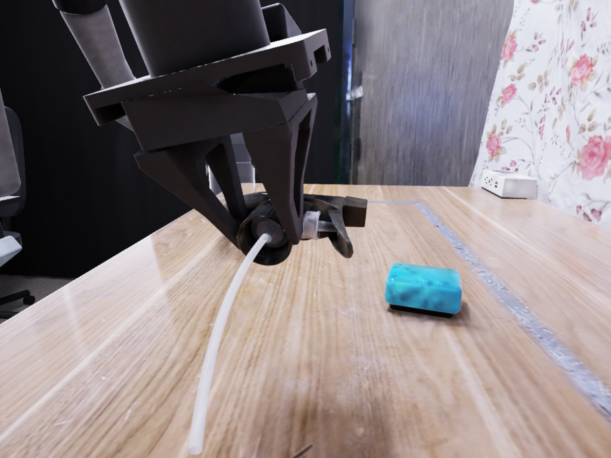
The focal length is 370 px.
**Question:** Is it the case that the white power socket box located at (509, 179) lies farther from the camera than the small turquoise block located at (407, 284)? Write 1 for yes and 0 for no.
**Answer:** 1

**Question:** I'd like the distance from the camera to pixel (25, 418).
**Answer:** 228 millimetres

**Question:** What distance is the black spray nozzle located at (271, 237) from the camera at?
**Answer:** 215 millimetres

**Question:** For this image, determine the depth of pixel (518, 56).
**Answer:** 954 millimetres

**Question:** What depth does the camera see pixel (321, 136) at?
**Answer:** 2109 millimetres

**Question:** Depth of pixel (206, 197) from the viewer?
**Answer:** 190 millimetres

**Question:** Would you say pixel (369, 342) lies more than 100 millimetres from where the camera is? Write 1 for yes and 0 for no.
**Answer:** 1

